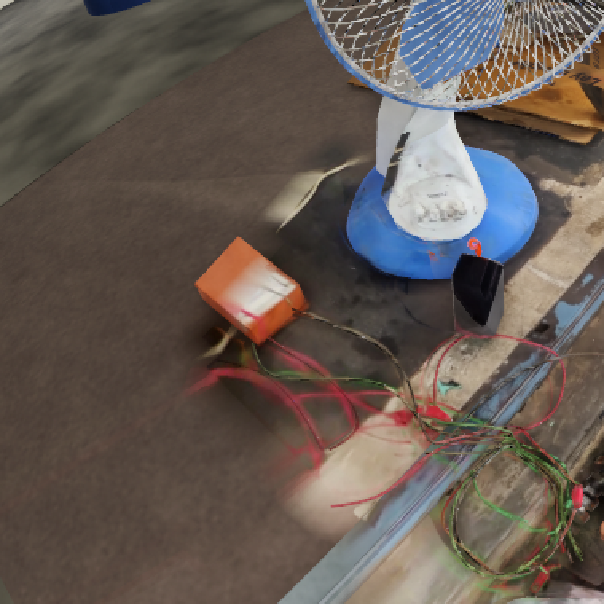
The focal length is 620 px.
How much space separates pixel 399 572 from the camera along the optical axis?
23.31 inches

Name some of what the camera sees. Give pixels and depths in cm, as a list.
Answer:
- black block [482, 319]: 62.7 cm
- small orange box [271, 300]: 79.0 cm

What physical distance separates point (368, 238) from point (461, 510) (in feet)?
1.26

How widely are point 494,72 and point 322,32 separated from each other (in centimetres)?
64.5

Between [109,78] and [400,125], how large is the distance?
1.13 metres

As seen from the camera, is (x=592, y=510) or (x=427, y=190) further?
(x=427, y=190)

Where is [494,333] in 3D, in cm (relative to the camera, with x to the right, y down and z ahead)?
(22.5, 3.8, 69.8)

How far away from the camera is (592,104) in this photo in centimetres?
92.3

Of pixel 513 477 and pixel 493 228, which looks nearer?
pixel 513 477

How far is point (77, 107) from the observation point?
1.54 metres

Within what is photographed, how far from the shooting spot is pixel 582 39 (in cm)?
108.9

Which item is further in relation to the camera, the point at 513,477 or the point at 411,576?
the point at 513,477

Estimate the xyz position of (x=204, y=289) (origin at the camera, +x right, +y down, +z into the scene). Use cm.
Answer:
(-13.3, -1.7, 84.0)

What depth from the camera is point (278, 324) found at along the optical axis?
799 mm

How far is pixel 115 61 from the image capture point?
1703 mm

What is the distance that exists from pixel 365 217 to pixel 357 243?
0.129ft

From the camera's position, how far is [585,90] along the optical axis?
37.84 inches

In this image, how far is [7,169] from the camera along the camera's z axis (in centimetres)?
140.9
